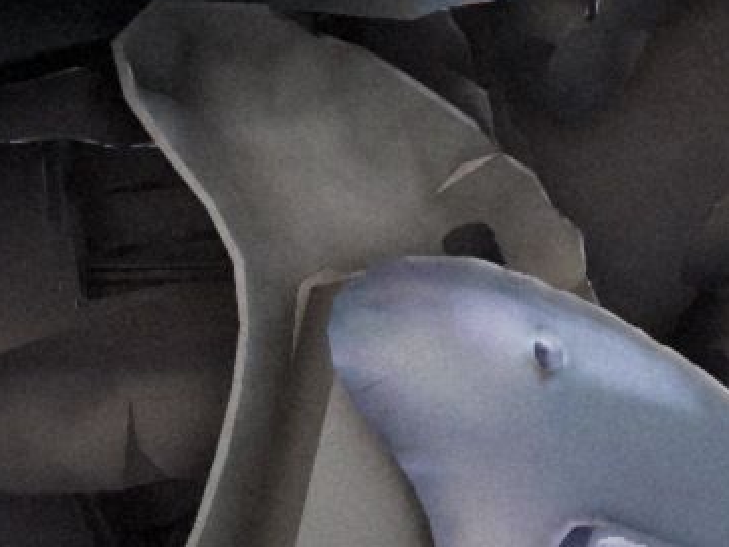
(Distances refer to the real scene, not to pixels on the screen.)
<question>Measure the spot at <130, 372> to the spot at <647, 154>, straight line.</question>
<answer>0.115 meters</answer>
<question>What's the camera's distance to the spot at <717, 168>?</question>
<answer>0.138 meters</answer>
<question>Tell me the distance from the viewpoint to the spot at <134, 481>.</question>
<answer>0.095 meters</answer>
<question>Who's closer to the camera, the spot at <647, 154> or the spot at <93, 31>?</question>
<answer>The spot at <93, 31></answer>
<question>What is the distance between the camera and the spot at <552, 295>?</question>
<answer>0.088 meters</answer>
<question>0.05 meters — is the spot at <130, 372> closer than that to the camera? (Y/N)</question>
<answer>N</answer>
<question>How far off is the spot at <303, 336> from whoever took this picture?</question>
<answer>0.090 meters</answer>
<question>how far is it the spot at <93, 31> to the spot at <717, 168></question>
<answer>0.124 meters</answer>
